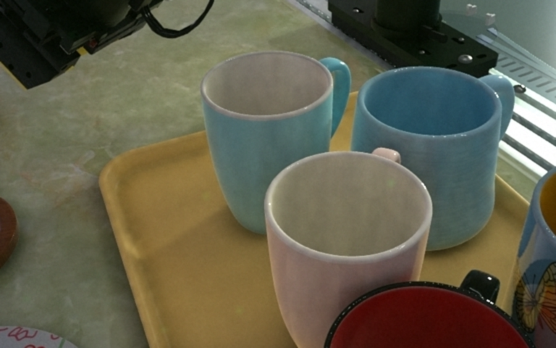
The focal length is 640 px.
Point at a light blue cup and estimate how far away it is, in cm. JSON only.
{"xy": [246, 116], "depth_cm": 36.6}
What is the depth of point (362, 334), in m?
0.294
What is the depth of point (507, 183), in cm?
48.1
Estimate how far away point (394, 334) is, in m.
0.305
